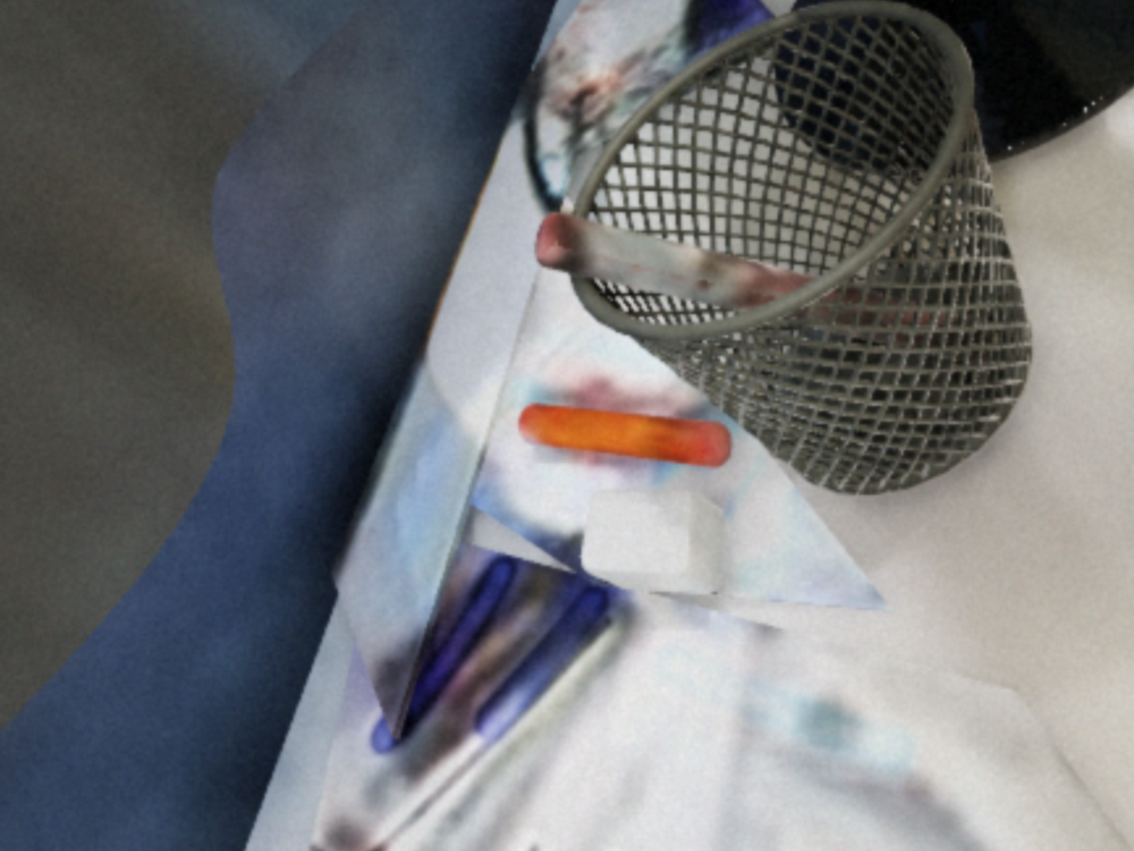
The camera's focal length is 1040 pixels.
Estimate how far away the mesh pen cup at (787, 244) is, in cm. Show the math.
Actual span ≈ 12.6 cm
Endpoints: (738, 34), (846, 497)
Span in the image = sqrt((846 - 738)^2 + (497 - 34)^2) = 475 px
Depth = focal length * actual span / span in the image = 1040 * 12.6 / 475 = 27.6 cm
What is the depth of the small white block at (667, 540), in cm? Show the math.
Actual span ≈ 3.9 cm
Endpoints: (584, 536), (722, 543)
Span in the image = sqrt((722 - 584)^2 + (543 - 536)^2) = 138 px
Depth = focal length * actual span / span in the image = 1040 * 3.9 / 138 = 29.4 cm
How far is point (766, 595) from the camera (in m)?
0.284
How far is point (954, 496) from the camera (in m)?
0.278
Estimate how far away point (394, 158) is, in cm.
41.6
